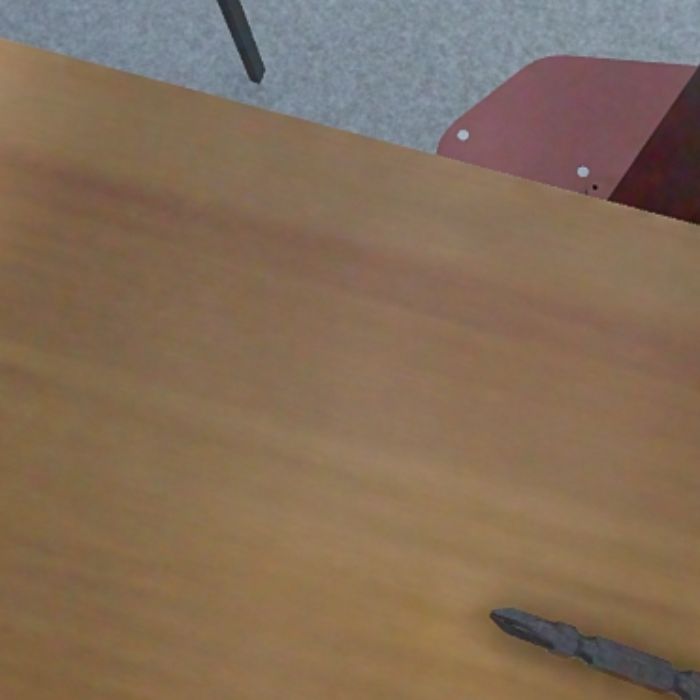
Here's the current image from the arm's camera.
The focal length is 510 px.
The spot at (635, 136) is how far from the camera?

That's 58.2 cm.

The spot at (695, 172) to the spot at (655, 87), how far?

roughly 32.0 cm

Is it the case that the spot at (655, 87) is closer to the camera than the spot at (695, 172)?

no

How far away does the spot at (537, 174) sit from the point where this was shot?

It's roughly 58.6 cm from the lens.

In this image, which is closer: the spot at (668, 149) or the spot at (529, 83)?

The closer one is the spot at (668, 149).

